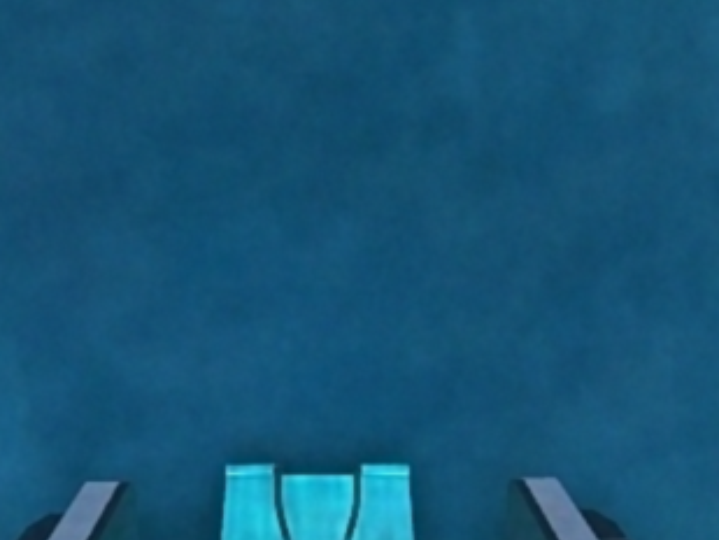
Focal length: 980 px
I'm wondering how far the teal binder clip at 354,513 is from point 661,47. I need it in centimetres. Roughly 9.9 centimetres in a straight line.
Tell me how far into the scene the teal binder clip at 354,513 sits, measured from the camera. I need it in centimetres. 16.0 centimetres.
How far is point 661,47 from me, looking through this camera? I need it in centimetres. I'd say 18.1 centimetres.
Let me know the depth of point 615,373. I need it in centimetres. I'd estimate 17.5 centimetres.
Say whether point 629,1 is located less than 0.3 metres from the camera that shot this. Yes
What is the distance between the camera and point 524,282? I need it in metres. The camera is 0.176 metres from point 524,282.
